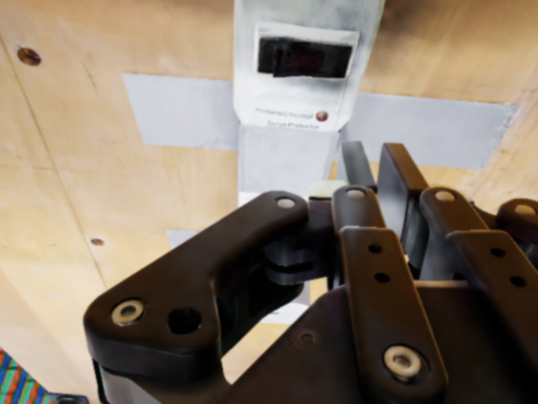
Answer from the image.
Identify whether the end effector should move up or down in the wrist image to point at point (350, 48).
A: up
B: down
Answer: A
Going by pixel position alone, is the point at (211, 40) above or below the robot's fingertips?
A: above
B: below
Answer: A
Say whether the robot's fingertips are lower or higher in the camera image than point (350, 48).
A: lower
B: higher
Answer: A
